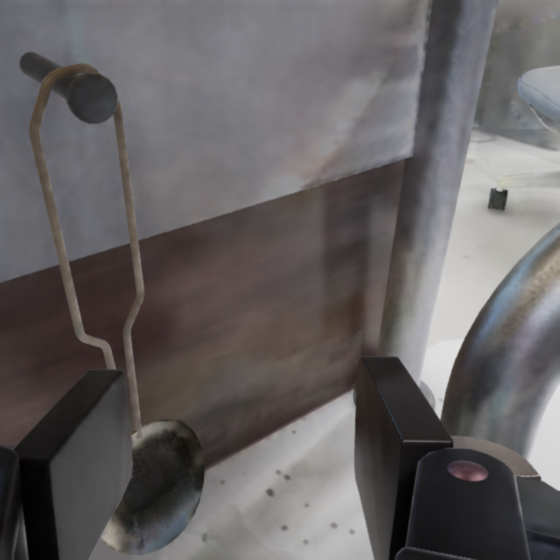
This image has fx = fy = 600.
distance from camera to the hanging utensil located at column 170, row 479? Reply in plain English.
The estimated depth of the hanging utensil located at column 170, row 479 from the camera is 190 mm.
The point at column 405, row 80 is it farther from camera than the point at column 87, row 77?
yes
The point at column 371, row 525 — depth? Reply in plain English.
The depth at the point at column 371, row 525 is 95 mm.
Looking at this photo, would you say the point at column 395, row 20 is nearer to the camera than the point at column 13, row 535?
no
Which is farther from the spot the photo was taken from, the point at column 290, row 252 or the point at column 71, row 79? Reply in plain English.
When the point at column 290, row 252 and the point at column 71, row 79 are compared by camera distance, the farther is the point at column 290, row 252.
